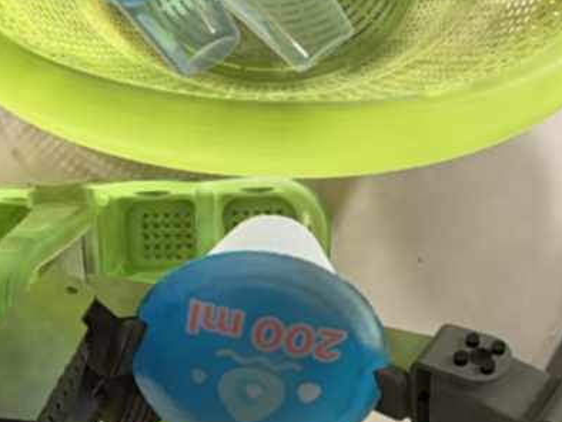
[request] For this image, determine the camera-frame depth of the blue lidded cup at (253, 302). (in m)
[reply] 0.099 m
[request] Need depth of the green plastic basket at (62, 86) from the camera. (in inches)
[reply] 4.1 in
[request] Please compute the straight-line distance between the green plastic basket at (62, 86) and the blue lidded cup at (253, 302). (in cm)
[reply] 8.0 cm
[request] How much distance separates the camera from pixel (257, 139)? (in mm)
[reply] 107 mm
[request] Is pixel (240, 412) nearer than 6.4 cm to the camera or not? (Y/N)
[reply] N
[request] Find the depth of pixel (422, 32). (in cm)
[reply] 24.0 cm
